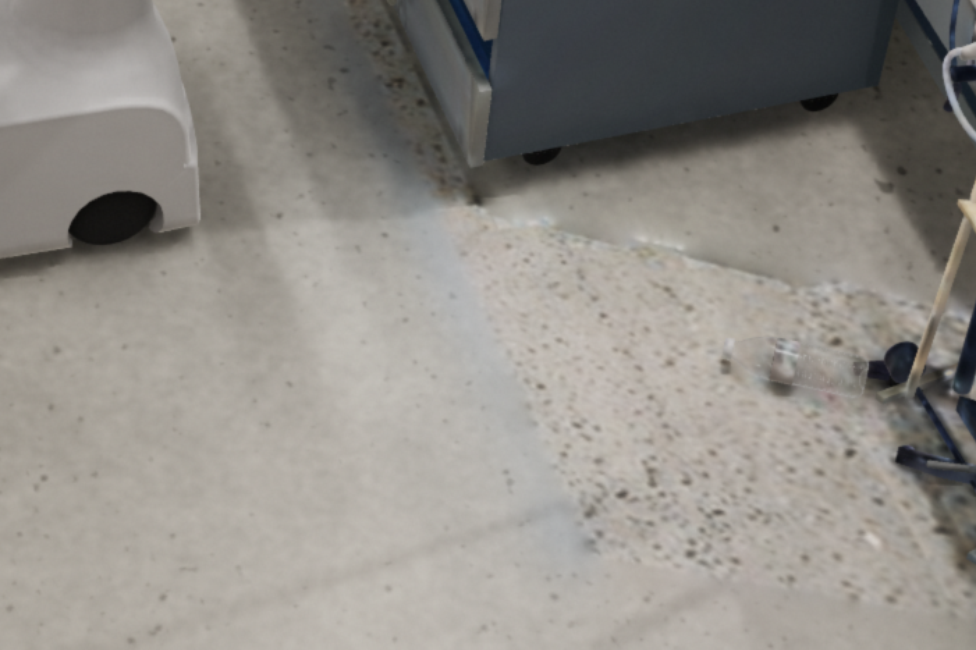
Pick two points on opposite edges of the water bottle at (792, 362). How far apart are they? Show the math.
Actual size ≈ 19.2 cm
Opposite edges: (724, 347), (865, 379)
Size in the image = √((865 - 724)² + (379 - 347)²) = 145 px
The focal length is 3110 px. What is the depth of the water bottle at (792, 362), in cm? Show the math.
Distance from the camera = focal length · actual size / size in the image = 3110 · 19.2 / 145 = 411.8 cm
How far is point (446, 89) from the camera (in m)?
4.313
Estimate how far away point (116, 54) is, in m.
4.053
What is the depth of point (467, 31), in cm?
426.0
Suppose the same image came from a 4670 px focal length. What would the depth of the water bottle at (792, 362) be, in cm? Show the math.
Distance from the camera = focal length · actual size / size in the image = 4670 · 19.2 / 145 = 618.4 cm
